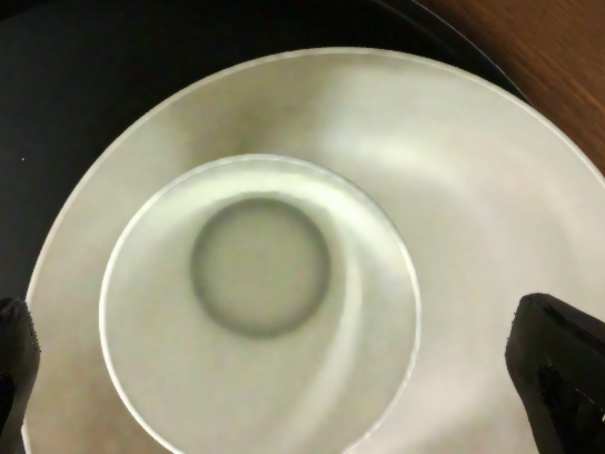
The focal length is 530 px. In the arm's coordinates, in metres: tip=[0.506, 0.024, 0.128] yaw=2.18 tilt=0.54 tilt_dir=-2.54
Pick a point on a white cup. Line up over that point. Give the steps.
White cup: at (211, 322)
Going straight down, the gripper lands at: (266, 254)
Error right in the image ≈ -0.021 m
Error up in the image ≈ -0.026 m
Image right, in the arm's axes = (cos(yaw), sin(yaw)) = (cos(2.18), sin(2.18)) = (-0.572, 0.820)
Image up, in the arm's axes = (-sin(yaw), cos(yaw)) = (-0.820, -0.572)
Move = error right · image right + error up · image up = -0.021 · (-0.572, 0.820) + (-0.026) · (-0.820, -0.572) = (0.033, -0.002) m
New position = tip + move = (0.506, 0.024) + (0.033, -0.002) = (0.539, 0.022) m
Length of the move = √(0.033² + (-0.002)²) = 0.033 m
Already lined up (within 0.02 m)? 0.033 ≥ 0.02, so no
